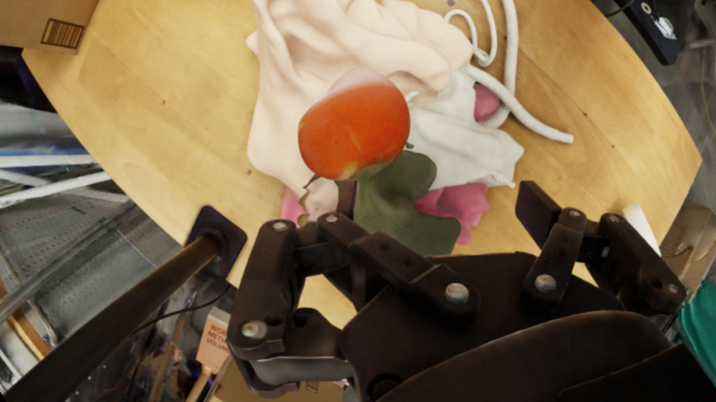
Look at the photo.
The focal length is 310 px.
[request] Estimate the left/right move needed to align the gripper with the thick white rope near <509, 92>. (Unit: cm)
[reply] right by 10.4cm
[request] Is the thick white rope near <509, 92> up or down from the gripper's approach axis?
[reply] up
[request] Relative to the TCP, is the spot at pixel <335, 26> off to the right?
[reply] no
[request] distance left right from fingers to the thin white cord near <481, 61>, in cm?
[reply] right by 8.0cm
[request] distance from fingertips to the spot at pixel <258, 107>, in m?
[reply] 0.216m
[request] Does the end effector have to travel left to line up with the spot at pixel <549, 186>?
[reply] no
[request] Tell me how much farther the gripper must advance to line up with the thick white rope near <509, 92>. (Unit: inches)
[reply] 6.2in
